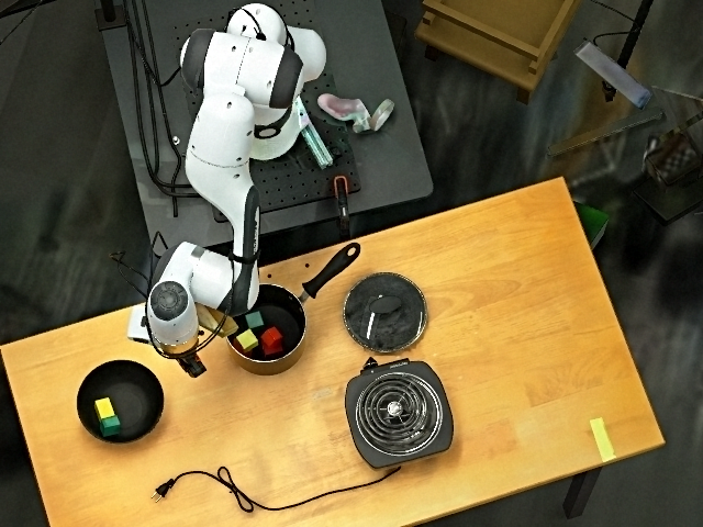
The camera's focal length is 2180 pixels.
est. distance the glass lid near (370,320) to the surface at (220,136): 0.73 m.
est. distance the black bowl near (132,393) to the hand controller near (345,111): 0.73 m.
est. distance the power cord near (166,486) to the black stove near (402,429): 0.47 m.
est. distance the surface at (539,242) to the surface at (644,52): 1.12 m.
